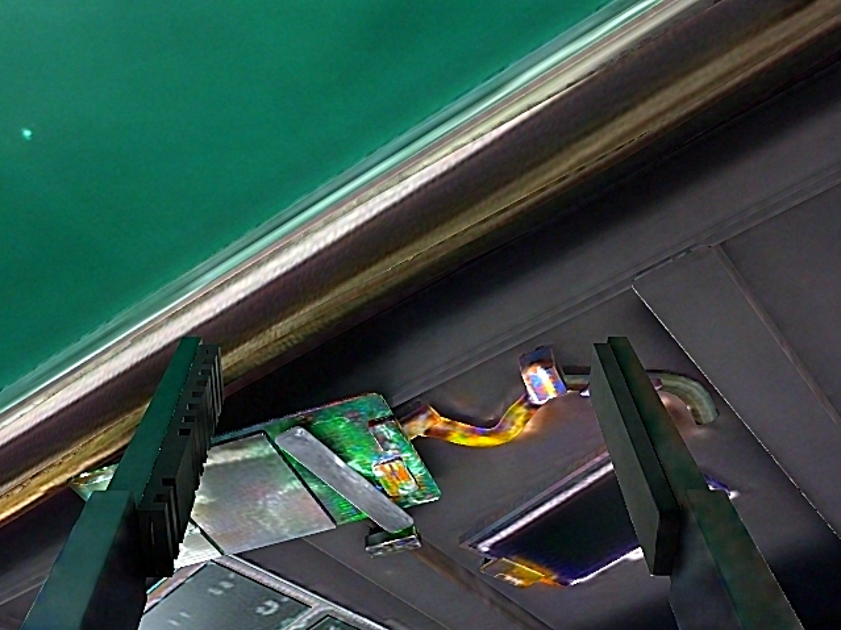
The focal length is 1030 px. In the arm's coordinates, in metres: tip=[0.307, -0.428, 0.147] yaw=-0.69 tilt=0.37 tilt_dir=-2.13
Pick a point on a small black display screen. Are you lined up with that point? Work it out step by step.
Small black display screen: at (578, 507)
Going straight down, the gripper lands at: (379, 56)
Offset right in the picture ≈ 0.057 m
Offset up in the picture ≈ -0.120 m
Picture right, in the arm's axes = (cos(yaw), sin(yaw)) = (cos(-0.69), sin(-0.69)) = (0.771, -0.637)
Picture up, in the arm's axes = (-sin(yaw), cos(yaw)) = (0.637, 0.771)
Move = offset right × picture right + offset up × picture up = 0.057 × (0.771, -0.637) + (-0.120) × (0.637, 0.771) = (-0.032, -0.129) m
New position = tip + move = (0.307, -0.428) + (-0.032, -0.129) = (0.275, -0.557) m
Distance to move = √((-0.032)² + (-0.129)²) = 0.133 m
Lined up (within 0.02 m)? 0.133 ≥ 0.02, so no
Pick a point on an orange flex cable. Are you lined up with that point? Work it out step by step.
Orange flex cable: at (420, 421)
Going straight down, the gripper lands at: (379, 56)
Offset right in the picture ≈ 0.007 m
Offset up in the picture ≈ -0.070 m
Picture right, in the arm's axes = (cos(yaw), sin(yaw)) = (cos(-0.69), sin(-0.69)) = (0.771, -0.637)
Picture up, in the arm's axes = (-sin(yaw), cos(yaw)) = (0.637, 0.771)
Move = offset right × picture right + offset up × picture up = 0.007 × (0.771, -0.637) + (-0.070) × (0.637, 0.771) = (-0.039, -0.058) m
New position = tip + move = (0.307, -0.428) + (-0.039, -0.058) = (0.268, -0.486) m
Distance to move = √((-0.039)² + (-0.058)²) = 0.070 m
Lined up (within 0.02 m)? 0.070 ≥ 0.02, so no
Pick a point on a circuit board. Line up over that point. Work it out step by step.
Circuit board: at (292, 492)
Going straight down, the gripper lands at: (379, 56)
Offset right in the picture ≈ -0.028 m
Offset up in the picture ≈ -0.093 m
Picture right, in the arm's axes = (cos(yaw), sin(yaw)) = (cos(-0.69), sin(-0.69)) = (0.771, -0.637)
Picture up, in the arm's axes = (-sin(yaw), cos(yaw)) = (0.637, 0.771)
Move = offset right × picture right + offset up × picture up = -0.028 × (0.771, -0.637) + (-0.093) × (0.637, 0.771) = (-0.081, -0.054) m
New position = tip + move = (0.307, -0.428) + (-0.081, -0.054) = (0.226, -0.482) m
Distance to move = √((-0.081)² + (-0.054)²) = 0.097 m
Already lined up (within 0.02 m)? 0.097 ≥ 0.02, so no
